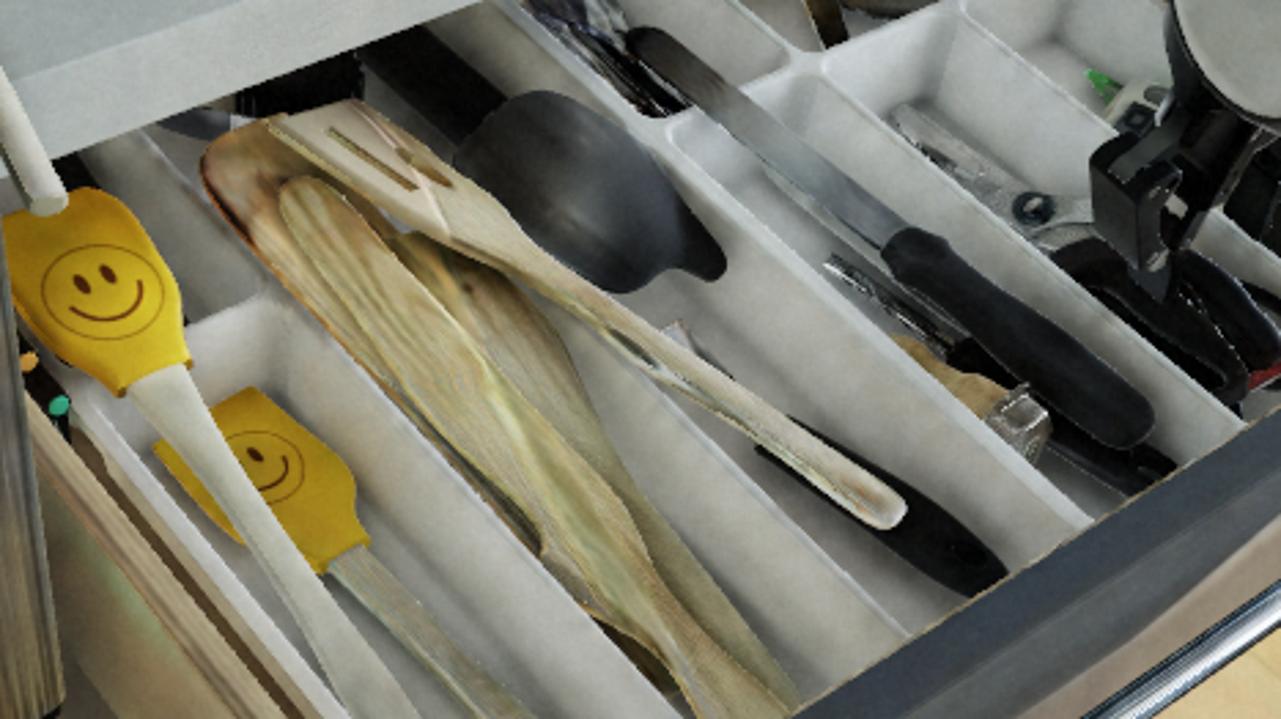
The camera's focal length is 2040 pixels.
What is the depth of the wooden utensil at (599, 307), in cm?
82.3
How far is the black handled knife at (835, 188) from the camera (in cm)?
91.6
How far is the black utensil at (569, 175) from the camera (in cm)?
86.1
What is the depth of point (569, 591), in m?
0.747
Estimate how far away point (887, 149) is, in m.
0.906
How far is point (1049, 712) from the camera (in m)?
0.732
